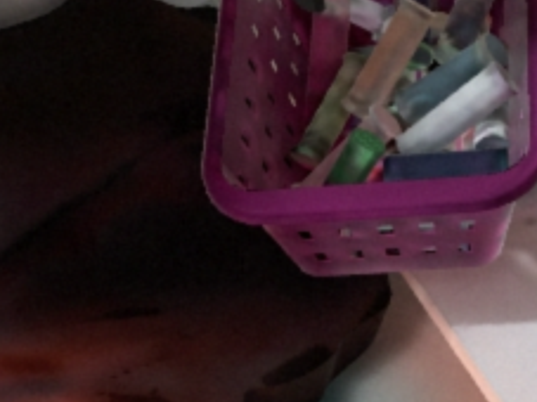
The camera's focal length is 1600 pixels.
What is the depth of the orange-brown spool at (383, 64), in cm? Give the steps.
Actual span ≈ 5.4 cm
Edges: (352, 114), (421, 5)
Span in the image = √((421 − 352)² + (114 − 5)²) = 129 px
Depth = focal length × actual span / span in the image = 1600 × 5.4 / 129 = 67.0 cm
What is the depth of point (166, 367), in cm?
68.7
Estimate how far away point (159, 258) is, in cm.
70.6
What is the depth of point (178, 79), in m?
0.78
